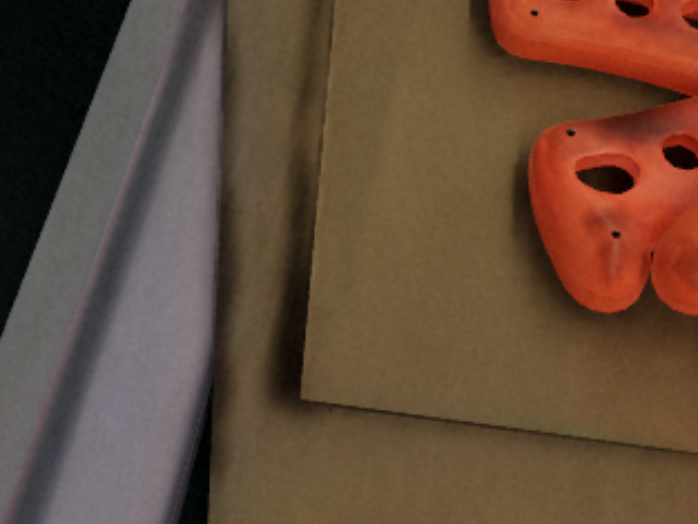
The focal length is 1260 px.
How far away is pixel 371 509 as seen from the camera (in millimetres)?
490

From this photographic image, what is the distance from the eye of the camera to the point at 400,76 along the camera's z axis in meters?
0.59

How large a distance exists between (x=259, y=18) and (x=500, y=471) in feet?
0.82

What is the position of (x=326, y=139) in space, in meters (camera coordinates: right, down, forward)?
(-0.010, -0.056, 0.571)

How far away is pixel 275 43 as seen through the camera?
0.60 meters

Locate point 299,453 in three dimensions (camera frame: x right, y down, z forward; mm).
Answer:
(-19, 75, 500)

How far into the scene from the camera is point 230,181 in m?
0.56

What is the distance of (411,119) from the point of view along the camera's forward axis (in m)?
0.58

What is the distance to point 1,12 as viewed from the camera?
623mm

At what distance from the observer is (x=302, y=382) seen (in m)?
0.51

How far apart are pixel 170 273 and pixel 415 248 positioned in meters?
0.11

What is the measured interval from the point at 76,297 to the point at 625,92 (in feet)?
0.89

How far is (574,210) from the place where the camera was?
52.0 cm

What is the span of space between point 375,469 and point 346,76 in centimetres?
19.1

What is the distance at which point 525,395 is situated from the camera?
0.51 meters

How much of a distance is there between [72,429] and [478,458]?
161mm

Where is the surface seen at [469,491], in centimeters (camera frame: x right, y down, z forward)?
(4.7, 8.9, 49.6)
